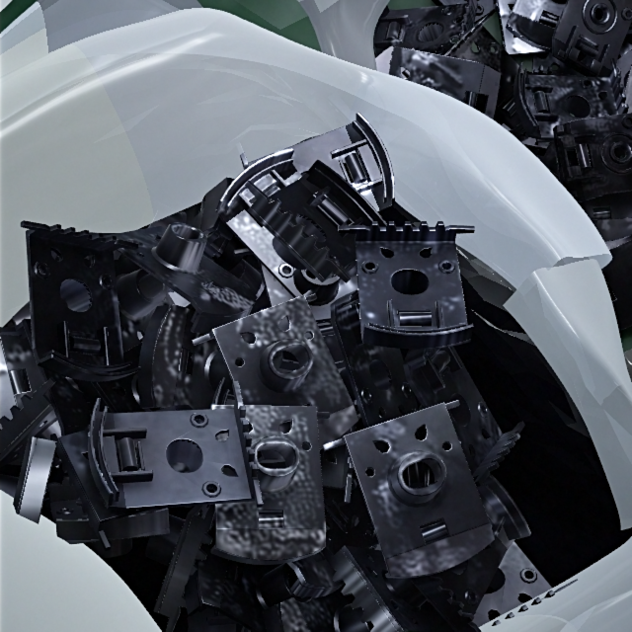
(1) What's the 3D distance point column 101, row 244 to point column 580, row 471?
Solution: 20.0 centimetres
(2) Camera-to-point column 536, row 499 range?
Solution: 62.8 centimetres
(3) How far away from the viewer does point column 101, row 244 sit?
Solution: 57.9 centimetres
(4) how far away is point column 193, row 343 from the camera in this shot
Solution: 57.6 centimetres
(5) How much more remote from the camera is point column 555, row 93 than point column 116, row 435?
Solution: 24.3 centimetres
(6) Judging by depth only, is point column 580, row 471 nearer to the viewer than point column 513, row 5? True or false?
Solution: true
